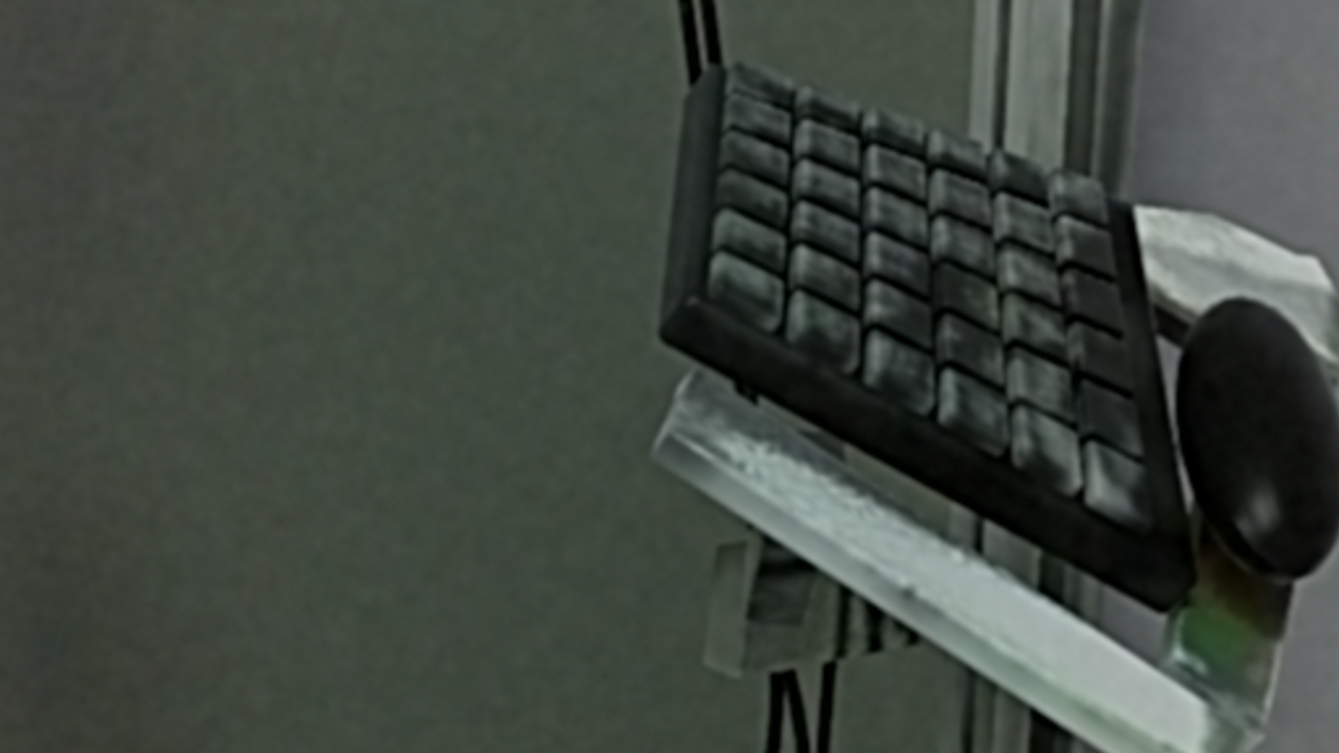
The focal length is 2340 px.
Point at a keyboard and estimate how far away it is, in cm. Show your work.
Position in the image: (1013, 388)
Opposite edges: (677, 153), (1171, 422)
Span in pixels = sqrt((1171 - 677)^2 + (422 - 153)^2) = 562 px
Actual span: about 10.2 cm
Depth = focal length * actual span / span in pixels = 2340 * 10.2 / 562 = 42.5 cm
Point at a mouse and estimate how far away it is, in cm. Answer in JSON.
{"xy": [1282, 474], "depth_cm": 40.3}
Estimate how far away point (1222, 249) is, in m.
0.513
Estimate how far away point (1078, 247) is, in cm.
44.9
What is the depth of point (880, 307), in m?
0.395
